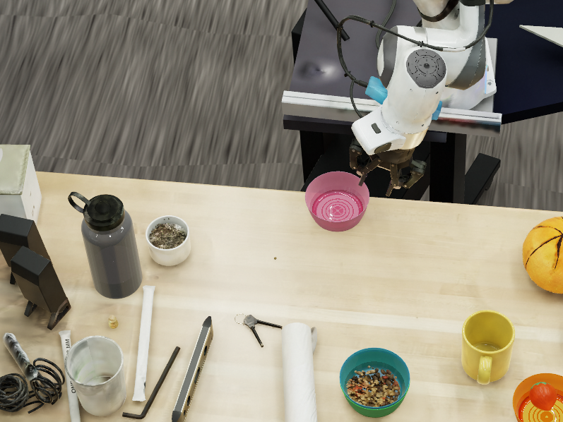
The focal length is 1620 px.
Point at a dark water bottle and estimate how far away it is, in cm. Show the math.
Location: (126, 273)
Endpoints: (88, 261), (137, 251)
Apparent span = sqrt((137 - 88)^2 + (261 - 251)^2) = 50 px
Actual span: about 8.9 cm
Distance from the camera = focal length * actual span / apparent span = 1620 * 8.9 / 50 = 288.4 cm
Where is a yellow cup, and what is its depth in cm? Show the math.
Location: (494, 356)
Endpoints: (487, 383), (489, 309)
Apparent span = sqrt((489 - 487)^2 + (383 - 309)^2) = 74 px
Actual span: about 13.0 cm
Distance from the camera = focal length * actual span / apparent span = 1620 * 13.0 / 74 = 284.6 cm
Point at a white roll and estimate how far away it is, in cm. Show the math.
Location: (300, 375)
Endpoints: (282, 372), (313, 372)
Apparent span = 313 - 282 = 31 px
Actual span: about 5.3 cm
Distance from the camera = focal length * actual span / apparent span = 1620 * 5.3 / 31 = 277.0 cm
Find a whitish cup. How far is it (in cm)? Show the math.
Location: (97, 392)
Endpoints: (92, 335), (98, 415)
Apparent span = sqrt((98 - 92)^2 + (415 - 335)^2) = 80 px
Actual span: about 14.1 cm
Distance from the camera = focal length * actual span / apparent span = 1620 * 14.1 / 80 = 285.5 cm
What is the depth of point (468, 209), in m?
2.992
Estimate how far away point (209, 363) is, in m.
2.833
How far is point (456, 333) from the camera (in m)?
2.829
